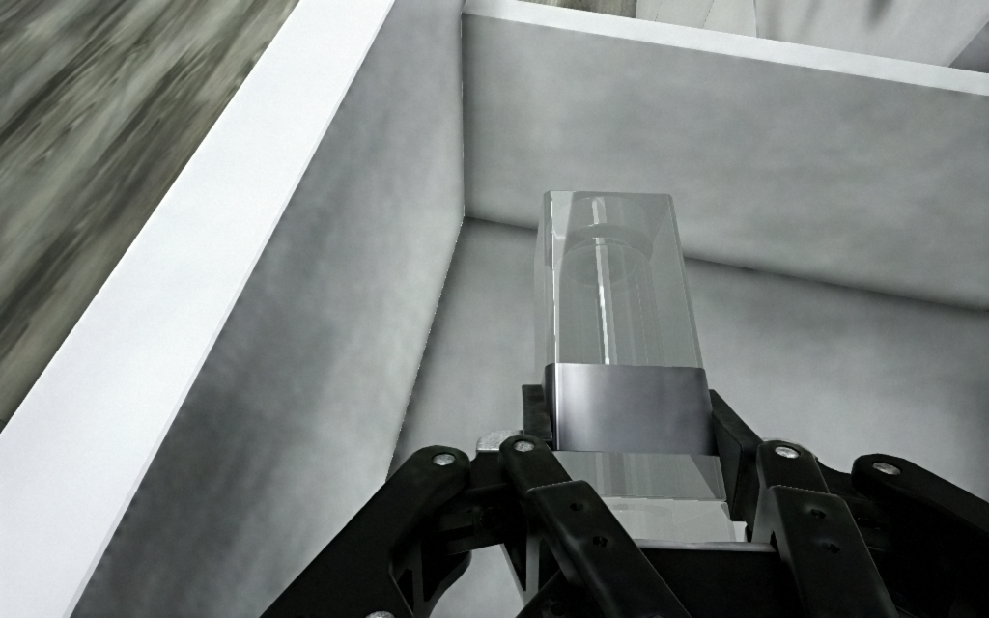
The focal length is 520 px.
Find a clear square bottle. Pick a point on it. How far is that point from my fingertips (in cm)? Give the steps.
Where the fingertips would meet: at (614, 410), depth ≈ 16.8 cm
Clear square bottle: at (633, 403), depth ≈ 14.6 cm
Ahead = object depth - fingertip depth = 14.6 - 16.8 = -2.2 cm
Right of the fingertips ≈ 0.0 cm
Down from the fingertips ≈ -0.6 cm
Straight-line distance = √(ahead² + right² + down²) = √((-2.2)² + 0.0² + (-0.6)²) = 2.3 cm
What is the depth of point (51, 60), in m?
1.332
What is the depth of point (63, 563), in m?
0.054
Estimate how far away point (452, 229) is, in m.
0.227
